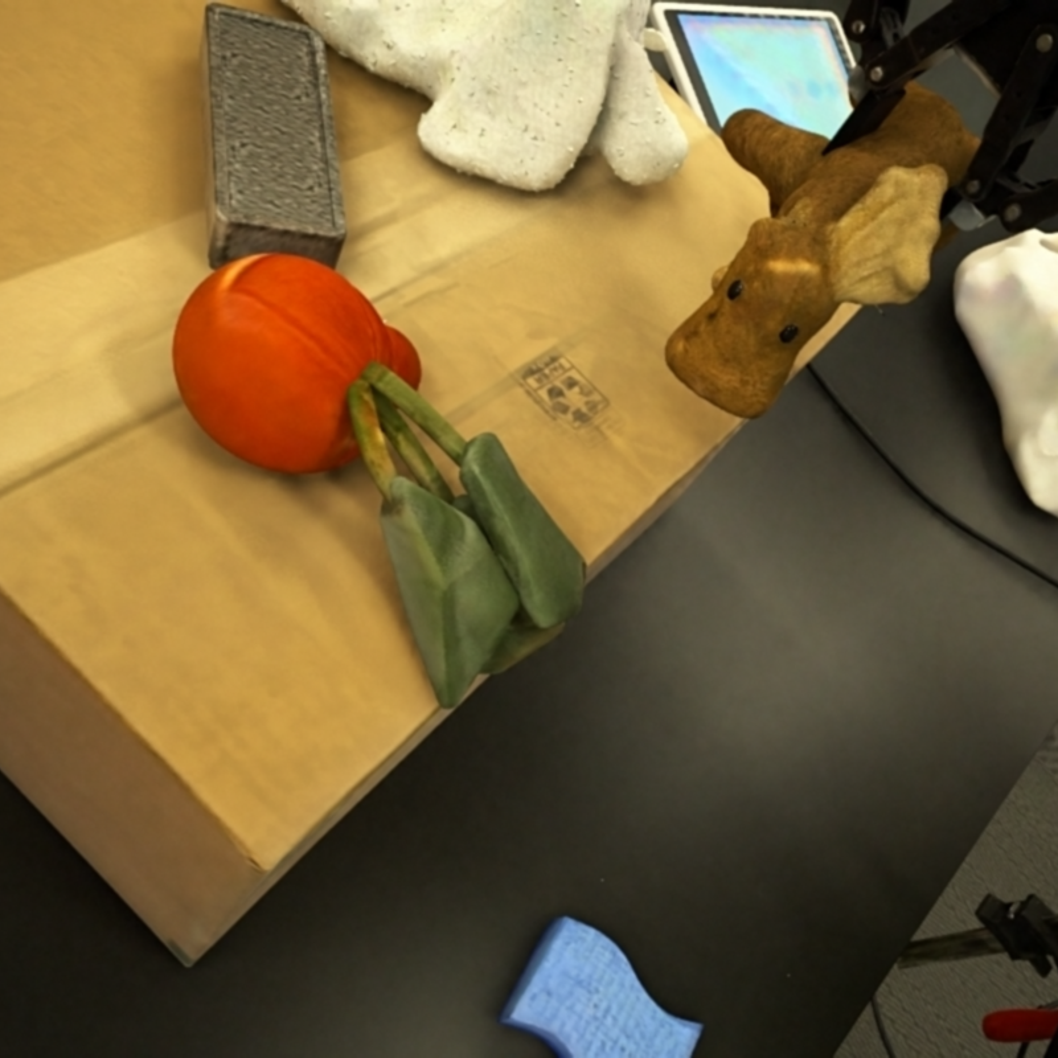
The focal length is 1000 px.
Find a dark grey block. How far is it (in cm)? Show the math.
Position in the image: (253, 115)
Opposite edges: (202, 139), (334, 133)
Span in the image = √((334 - 202)² + (139 - 133)²) = 132 px
Actual span ≈ 5.3 cm
Distance = focal length · actual span / span in the image = 1000 · 5.3 / 132 = 40.2 cm
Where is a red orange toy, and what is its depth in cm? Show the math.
Position in the image: (255, 361)
Opposite edges: (212, 273), (535, 649)
Span in the image = √((535 - 212)² + (649 - 273)²) = 496 px
Actual span ≈ 17.3 cm
Distance = focal length · actual span / span in the image = 1000 · 17.3 / 496 = 34.9 cm
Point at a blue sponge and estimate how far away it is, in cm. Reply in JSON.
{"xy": [569, 995], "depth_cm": 57.5}
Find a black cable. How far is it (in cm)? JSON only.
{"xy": [1025, 565], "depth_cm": 95.8}
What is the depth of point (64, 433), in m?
0.348
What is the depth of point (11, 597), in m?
0.316
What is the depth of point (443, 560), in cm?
35.3
